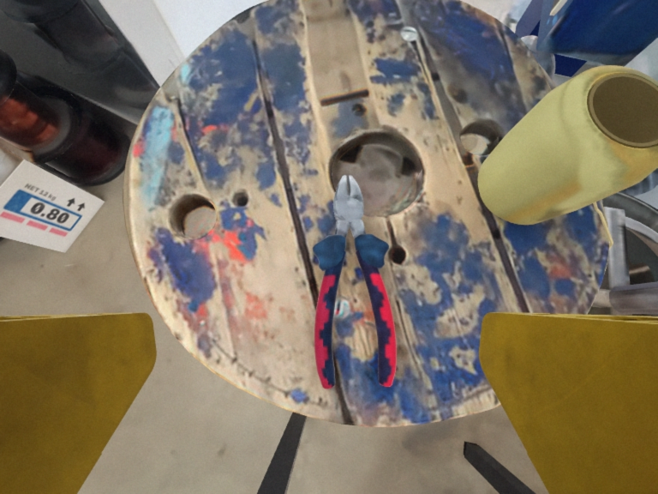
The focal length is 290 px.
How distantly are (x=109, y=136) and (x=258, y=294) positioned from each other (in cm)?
131.9

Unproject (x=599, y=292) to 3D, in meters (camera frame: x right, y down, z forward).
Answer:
(0.622, 0.105, 0.678)

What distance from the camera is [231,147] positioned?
10.71 inches

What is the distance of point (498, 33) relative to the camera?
0.305m

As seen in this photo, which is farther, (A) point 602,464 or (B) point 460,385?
(B) point 460,385

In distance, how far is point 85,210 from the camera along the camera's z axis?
3.548 feet

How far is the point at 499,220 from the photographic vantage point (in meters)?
0.258

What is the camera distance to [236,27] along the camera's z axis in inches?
11.96

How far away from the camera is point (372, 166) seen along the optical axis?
0.292m

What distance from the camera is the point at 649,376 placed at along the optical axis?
0.123 ft

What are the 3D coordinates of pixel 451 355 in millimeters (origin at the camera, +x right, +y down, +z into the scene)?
(97, 85, 232)

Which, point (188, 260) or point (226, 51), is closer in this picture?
point (188, 260)

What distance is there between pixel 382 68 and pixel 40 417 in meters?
0.336

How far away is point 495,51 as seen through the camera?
0.299 m

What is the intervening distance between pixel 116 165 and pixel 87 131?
152 millimetres

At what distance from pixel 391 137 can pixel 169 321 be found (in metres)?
0.253

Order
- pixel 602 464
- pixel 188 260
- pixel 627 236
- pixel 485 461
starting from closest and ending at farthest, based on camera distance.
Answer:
pixel 602 464, pixel 188 260, pixel 485 461, pixel 627 236

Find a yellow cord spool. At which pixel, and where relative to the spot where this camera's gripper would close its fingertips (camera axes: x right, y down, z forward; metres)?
[566, 151], offset (0.139, -0.078, 0.092)
